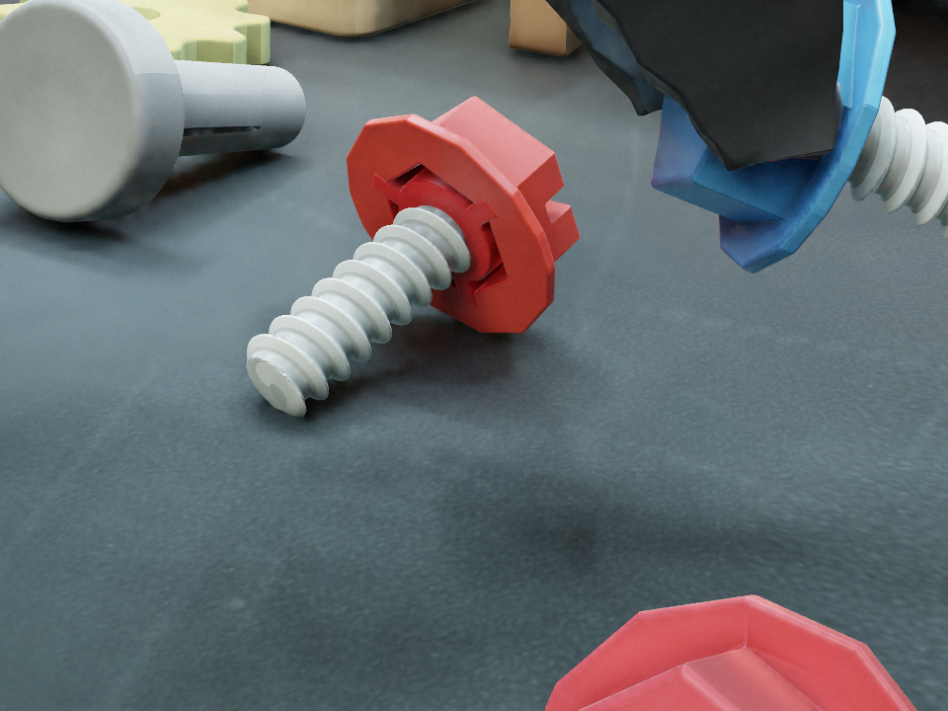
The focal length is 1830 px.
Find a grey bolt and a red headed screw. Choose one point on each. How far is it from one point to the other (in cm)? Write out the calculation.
Grey bolt: at (44, 118), depth ≈ 27.3 cm
Red headed screw: at (426, 191), depth ≈ 24.2 cm
Gap across the image ≈ 6.1 cm
Depth gap = 27.3 − 24.2 = 3.1 cm
Straight-line distance = √(gap across the image² + depth gap²) = √(6.1² + 3.1²) = 6.8 cm
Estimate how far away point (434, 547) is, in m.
0.20
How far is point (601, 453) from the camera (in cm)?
22.7
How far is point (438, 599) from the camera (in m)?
0.19
